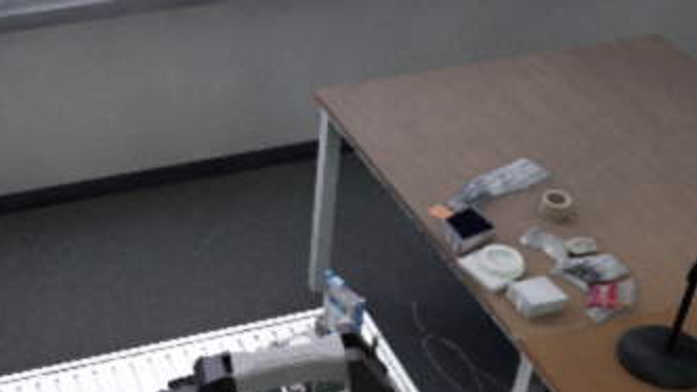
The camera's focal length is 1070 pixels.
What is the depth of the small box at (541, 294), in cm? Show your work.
Real size: about 11.3 cm
Endpoints: (512, 301), (560, 291)
Size in pixels = sqrt((560 - 512)^2 + (301 - 291)^2) = 49 px
Depth = focal length * real size / size in pixels = 1070 * 11.3 / 49 = 246.8 cm
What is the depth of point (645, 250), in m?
2.66
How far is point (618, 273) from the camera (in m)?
2.57
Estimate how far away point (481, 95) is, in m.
3.23
